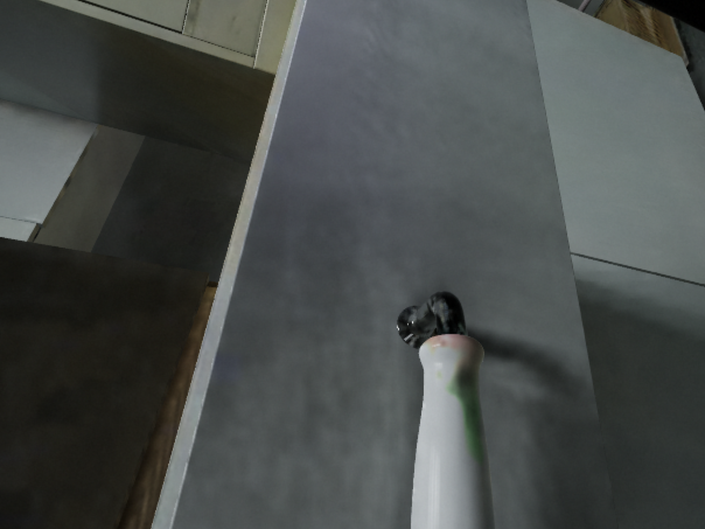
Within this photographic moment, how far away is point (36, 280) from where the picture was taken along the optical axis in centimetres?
58.1

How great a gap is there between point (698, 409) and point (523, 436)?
48.0cm

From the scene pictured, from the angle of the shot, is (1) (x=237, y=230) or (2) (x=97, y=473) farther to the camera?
(2) (x=97, y=473)

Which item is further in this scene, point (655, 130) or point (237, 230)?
point (655, 130)

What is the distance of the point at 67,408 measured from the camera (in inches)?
18.77

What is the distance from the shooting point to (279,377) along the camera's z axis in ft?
0.417

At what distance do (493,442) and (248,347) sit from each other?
78mm

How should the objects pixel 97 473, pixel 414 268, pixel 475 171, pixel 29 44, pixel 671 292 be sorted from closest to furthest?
pixel 414 268
pixel 475 171
pixel 97 473
pixel 671 292
pixel 29 44

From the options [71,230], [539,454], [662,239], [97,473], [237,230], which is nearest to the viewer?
[539,454]

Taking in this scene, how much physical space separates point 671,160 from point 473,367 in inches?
31.00

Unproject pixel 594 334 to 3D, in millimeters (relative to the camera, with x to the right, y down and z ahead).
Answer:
(278, 80, 463)

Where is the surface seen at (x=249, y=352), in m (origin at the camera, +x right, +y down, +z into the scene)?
(-0.026, 0.024, 0.129)

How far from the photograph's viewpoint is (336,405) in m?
0.126

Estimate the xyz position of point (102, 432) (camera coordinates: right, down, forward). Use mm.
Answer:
(-227, 159, 465)

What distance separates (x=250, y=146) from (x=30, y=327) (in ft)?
2.230

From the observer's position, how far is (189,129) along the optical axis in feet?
3.543

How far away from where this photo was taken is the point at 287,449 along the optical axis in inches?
4.67

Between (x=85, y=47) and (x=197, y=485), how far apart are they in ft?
2.554

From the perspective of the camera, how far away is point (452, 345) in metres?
0.104

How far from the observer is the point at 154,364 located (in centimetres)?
52.9

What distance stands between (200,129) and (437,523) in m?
1.082

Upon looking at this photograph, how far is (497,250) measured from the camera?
0.167 metres

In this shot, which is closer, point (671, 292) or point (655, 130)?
point (671, 292)
